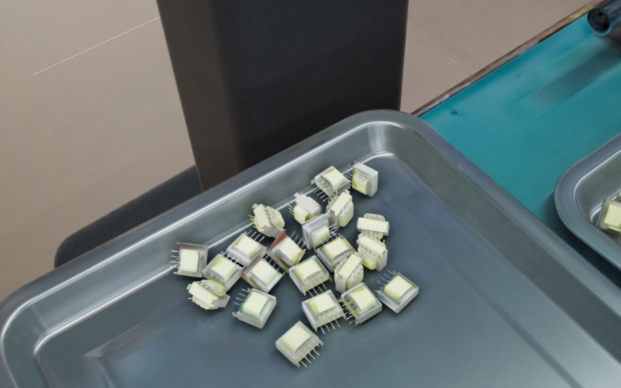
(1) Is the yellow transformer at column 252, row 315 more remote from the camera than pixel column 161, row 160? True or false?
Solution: false
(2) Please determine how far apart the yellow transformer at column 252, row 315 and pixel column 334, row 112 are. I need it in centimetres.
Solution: 25.9 centimetres
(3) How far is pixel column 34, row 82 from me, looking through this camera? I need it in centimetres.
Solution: 163.4 centimetres
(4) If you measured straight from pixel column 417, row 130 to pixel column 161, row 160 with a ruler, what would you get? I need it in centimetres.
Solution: 108.1 centimetres
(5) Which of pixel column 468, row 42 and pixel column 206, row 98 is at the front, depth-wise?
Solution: pixel column 206, row 98
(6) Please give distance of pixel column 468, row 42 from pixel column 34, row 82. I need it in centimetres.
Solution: 101.5 centimetres
